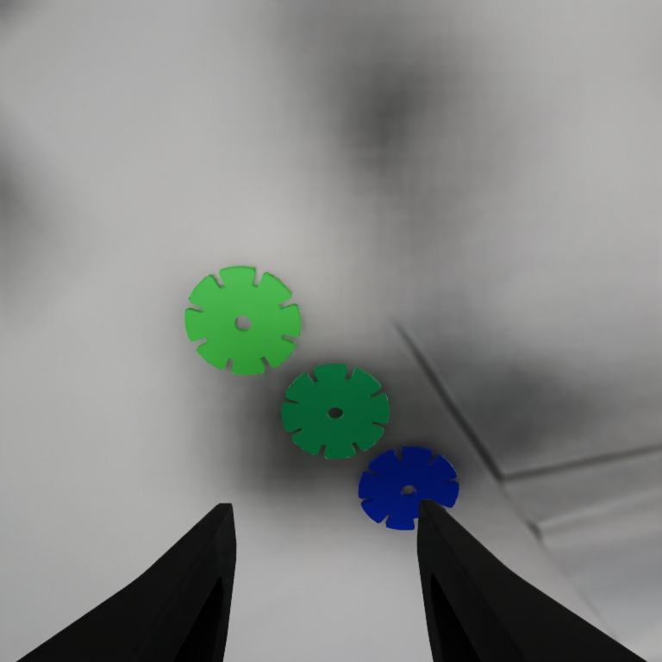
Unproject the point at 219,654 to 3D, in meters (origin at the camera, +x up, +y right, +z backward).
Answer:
(-0.061, -0.021, -0.098)

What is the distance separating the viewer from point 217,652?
0.316ft

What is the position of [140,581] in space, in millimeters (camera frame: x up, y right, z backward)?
(-37, -28, -77)

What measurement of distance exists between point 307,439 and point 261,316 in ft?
0.138

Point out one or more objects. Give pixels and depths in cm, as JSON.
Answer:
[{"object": "green snowflake block", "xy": [334, 396], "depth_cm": 15.5}, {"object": "lime snowflake block", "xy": [218, 303], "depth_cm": 14.4}, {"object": "blue snowflake block", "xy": [381, 494], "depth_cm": 16.9}]

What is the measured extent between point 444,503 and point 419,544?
61 mm

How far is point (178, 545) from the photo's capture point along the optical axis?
89 mm

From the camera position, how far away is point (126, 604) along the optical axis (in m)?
0.070

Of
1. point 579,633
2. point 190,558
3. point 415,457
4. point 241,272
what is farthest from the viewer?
point 415,457

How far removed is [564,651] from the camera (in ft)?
0.193

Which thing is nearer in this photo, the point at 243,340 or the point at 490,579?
the point at 490,579

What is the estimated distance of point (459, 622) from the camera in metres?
0.096

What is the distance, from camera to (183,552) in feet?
0.282

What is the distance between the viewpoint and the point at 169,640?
0.071 meters

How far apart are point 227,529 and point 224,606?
0.55 inches

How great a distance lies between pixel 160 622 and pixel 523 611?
4.7 cm

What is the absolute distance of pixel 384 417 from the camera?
0.518 ft

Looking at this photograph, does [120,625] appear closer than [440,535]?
Yes
